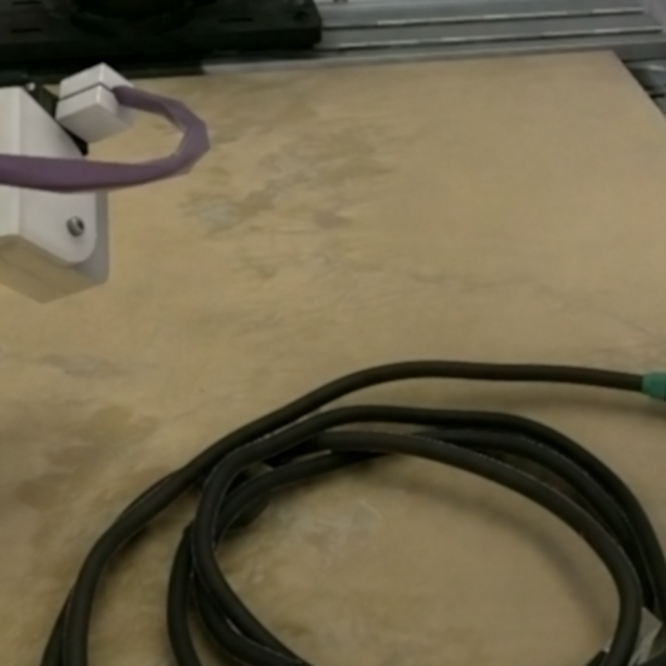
<question>Find out if point (318, 308) is farther than 1 meter from the camera
Return JSON.</question>
<answer>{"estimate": false}</answer>
<question>how far away is point (203, 175) from point (337, 658)
Answer in m. Roughly is fine. Return JSON.</question>
<answer>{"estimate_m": 0.31}</answer>
<question>Estimate the real-world distance between point (493, 44) and point (425, 151). Answer in m. Roughly is fine. Return JSON.</question>
<answer>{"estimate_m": 0.13}</answer>
<question>Length of the straight line joining point (97, 662) and point (318, 308) (m)? Roughly is fine. Return JSON.</question>
<answer>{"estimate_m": 0.19}</answer>
<question>Find the distance between point (203, 175) and the camera. Answer in m. Roughly is fine. Return JSON.</question>
<answer>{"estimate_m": 0.65}</answer>
<question>Would you say point (629, 445) lies more than 1 meter from where the camera is? Return JSON.</question>
<answer>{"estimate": false}</answer>
<question>please estimate depth for point (425, 151)
Answer in m. Roughly is fine. Return JSON.</question>
<answer>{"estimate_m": 0.67}</answer>
<question>Between point (493, 44) and point (97, 662), which is further from where the shot was taken? Return JSON.</question>
<answer>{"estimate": "point (493, 44)"}</answer>
